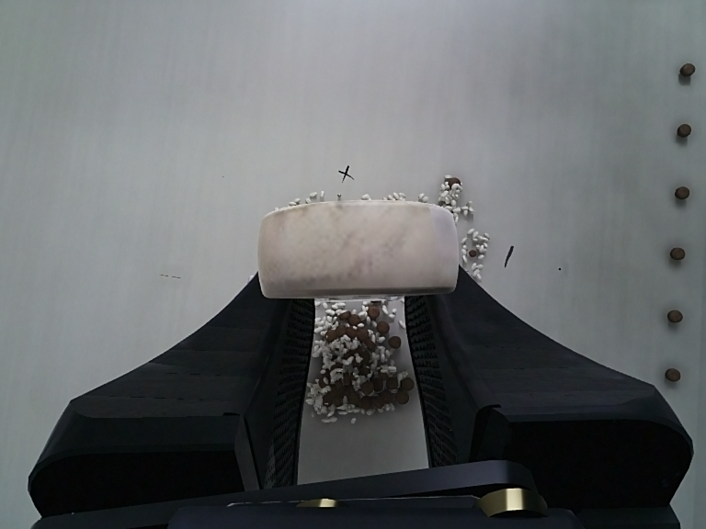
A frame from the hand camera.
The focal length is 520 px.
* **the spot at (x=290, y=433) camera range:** 3.8 in
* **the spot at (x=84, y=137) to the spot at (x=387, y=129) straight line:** 7.3 in
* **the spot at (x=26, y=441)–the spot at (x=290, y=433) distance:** 11.0 in
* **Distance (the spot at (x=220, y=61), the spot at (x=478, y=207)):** 7.2 in
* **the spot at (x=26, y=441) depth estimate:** 11.9 in
